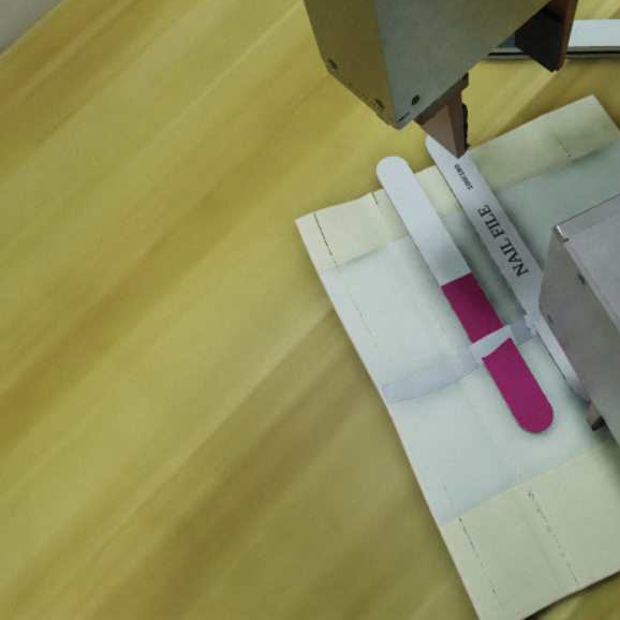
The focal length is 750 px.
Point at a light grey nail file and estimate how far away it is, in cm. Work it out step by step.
Position in the image: (489, 230)
Edge pixels: (473, 227), (502, 210)
Size in pixels = sqrt((502 - 473)^2 + (227 - 210)^2) = 34 px
True size ≈ 2.0 cm
Depth = focal length * true size / size in pixels = 750 * 2.0 / 34 = 44.1 cm
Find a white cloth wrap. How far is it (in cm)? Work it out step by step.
Position in the image: (588, 473)
Edge pixels: (381, 188), (581, 588)
Size in pixels = sqrt((581 - 381)^2 + (588 - 188)^2) = 447 px
True size ≈ 23.2 cm
Depth = focal length * true size / size in pixels = 750 * 23.2 / 447 = 38.9 cm
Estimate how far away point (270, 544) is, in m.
0.385
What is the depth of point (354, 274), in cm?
41.5
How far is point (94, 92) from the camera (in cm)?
51.3
